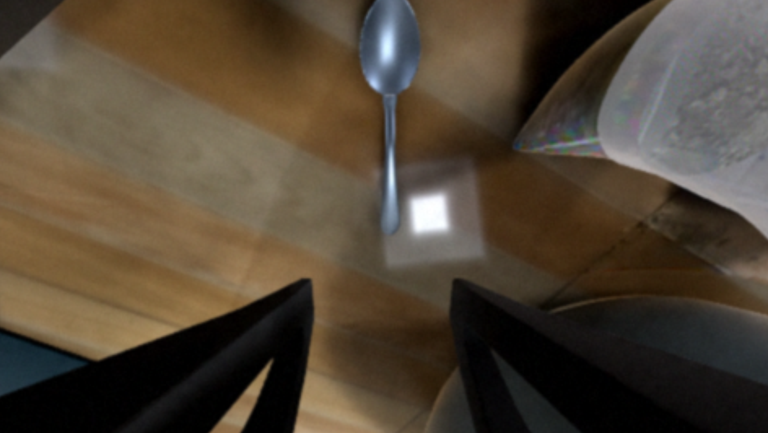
- TCP correction for the silver metal spoon located at (388, 67): right 1 centimetre; up 7 centimetres
- the silver metal spoon located at (388, 67) offset from the fingertips along pointing direction: 10 centimetres
- pixel (4, 362) left-right relation to gripper: left
